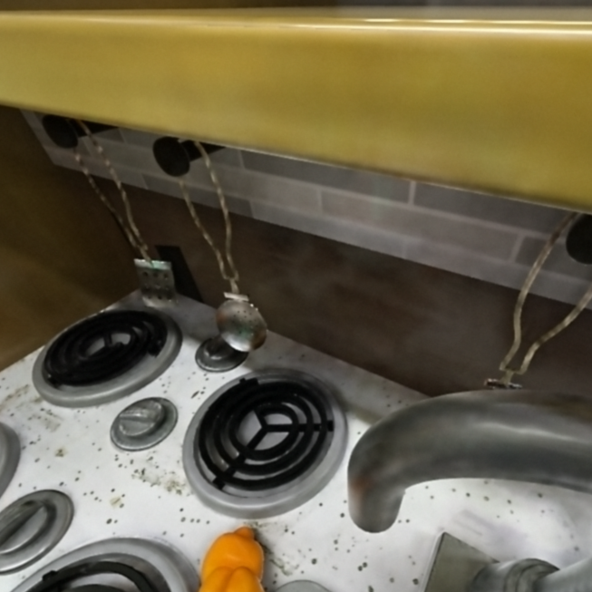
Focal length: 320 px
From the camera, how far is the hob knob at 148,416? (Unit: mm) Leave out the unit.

275

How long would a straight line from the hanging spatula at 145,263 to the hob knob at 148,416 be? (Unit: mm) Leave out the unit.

127

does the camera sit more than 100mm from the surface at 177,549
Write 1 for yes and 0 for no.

1

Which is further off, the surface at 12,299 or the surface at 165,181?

surface at 12,299

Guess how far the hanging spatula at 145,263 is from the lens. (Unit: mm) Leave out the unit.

305

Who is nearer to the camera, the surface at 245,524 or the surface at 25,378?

surface at 245,524

